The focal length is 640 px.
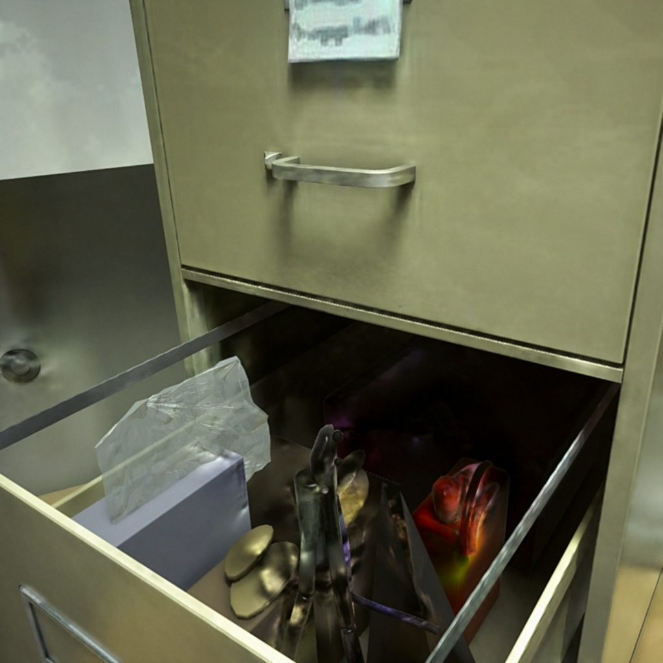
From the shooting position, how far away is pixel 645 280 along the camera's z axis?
319 millimetres

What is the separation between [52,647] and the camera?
1.073ft

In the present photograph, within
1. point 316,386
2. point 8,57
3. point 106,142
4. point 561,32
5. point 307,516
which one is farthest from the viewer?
point 106,142

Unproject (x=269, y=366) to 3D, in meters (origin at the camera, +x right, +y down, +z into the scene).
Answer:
(-0.064, 0.037, 0.662)

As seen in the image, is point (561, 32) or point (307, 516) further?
point (307, 516)

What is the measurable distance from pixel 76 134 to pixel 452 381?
1.937 feet

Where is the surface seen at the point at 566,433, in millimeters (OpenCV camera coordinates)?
(224, 97, 609)

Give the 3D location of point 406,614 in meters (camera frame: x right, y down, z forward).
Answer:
(0.046, 0.176, 0.396)

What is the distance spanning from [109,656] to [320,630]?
26.4cm

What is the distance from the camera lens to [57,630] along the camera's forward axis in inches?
12.30

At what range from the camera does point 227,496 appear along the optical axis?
0.470 meters

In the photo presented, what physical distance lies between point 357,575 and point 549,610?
0.599ft

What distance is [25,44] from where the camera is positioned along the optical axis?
2.601 feet

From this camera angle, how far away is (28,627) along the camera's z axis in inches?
13.37

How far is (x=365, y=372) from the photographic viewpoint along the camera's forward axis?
73.1 cm

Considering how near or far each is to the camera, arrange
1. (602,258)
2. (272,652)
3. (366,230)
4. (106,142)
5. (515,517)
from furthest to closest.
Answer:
(106,142) → (515,517) → (366,230) → (602,258) → (272,652)

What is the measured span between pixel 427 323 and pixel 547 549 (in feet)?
1.160

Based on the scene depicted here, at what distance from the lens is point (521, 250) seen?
35.1cm

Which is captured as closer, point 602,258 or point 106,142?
point 602,258

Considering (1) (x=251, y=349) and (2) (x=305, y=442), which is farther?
(2) (x=305, y=442)

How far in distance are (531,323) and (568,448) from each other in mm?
308

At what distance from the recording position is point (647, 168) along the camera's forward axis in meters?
0.300

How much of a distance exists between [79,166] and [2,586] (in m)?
0.659
